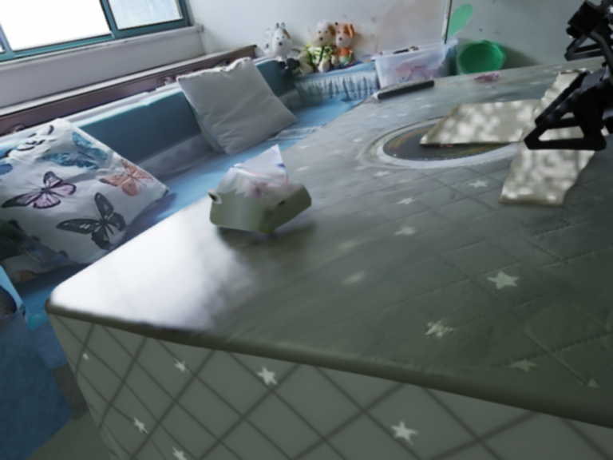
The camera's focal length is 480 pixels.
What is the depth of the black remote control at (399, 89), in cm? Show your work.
Physical size ~ 15.7 cm
Opposite edges: (375, 96), (434, 81)
Apparent size = sqrt((434 - 375)**2 + (96 - 81)**2) = 61 px
Distance from the camera = focal length * physical size / apparent size = 480 * 15.7 / 61 = 123.5 cm
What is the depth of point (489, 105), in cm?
93.3
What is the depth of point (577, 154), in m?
0.61
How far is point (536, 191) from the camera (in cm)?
54.3
